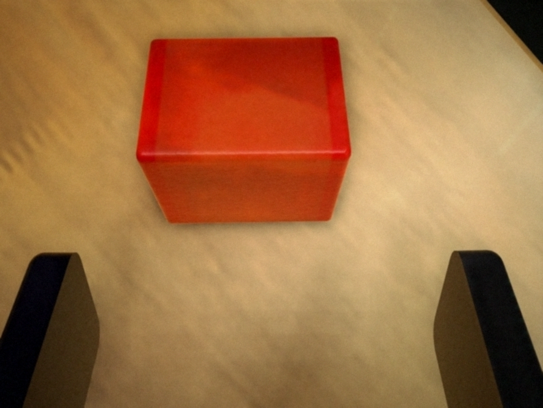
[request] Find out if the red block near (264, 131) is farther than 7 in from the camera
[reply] no
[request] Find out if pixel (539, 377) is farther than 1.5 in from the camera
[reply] yes
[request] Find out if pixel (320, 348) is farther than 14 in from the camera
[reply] no
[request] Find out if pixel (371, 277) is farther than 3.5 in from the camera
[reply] yes
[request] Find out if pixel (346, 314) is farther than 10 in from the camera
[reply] no
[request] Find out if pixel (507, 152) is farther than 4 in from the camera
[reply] yes
